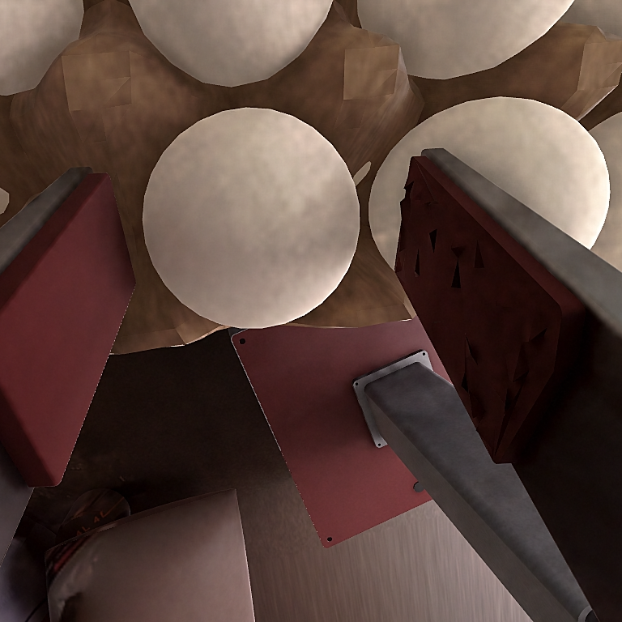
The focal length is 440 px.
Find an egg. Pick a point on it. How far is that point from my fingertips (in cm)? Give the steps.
Where the fingertips would meet: at (260, 224), depth ≈ 7.7 cm
Egg: at (249, 181), depth ≈ 6.6 cm
Forward = object depth - fingertip depth = 6.6 - 7.7 = -1.1 cm
Right of the fingertips ≈ -0.1 cm
Down from the fingertips ≈ -0.4 cm
Distance = sqrt(forward^2 + right^2 + down^2) = sqrt((-1.1)^2 + (-0.1)^2 + (-0.4)^2) = 1.2 cm
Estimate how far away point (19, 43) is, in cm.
7.6
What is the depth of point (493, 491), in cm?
58.2
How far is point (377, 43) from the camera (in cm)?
8.4
